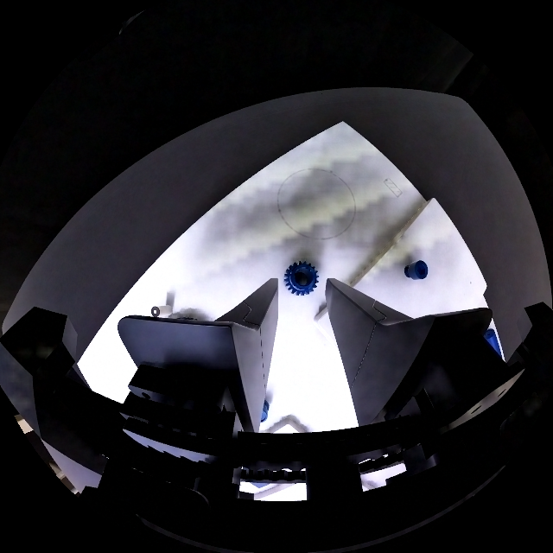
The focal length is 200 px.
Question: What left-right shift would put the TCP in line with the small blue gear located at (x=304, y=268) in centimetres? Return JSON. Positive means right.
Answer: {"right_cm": 0.3}

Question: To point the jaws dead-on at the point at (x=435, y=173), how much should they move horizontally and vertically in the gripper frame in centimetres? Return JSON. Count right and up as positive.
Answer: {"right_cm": 15.9, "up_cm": 8.6}

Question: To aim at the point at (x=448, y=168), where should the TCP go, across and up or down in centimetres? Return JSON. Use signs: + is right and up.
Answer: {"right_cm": 18.7, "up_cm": 9.9}

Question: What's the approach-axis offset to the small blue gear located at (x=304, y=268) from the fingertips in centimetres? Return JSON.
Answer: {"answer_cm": 1.6}

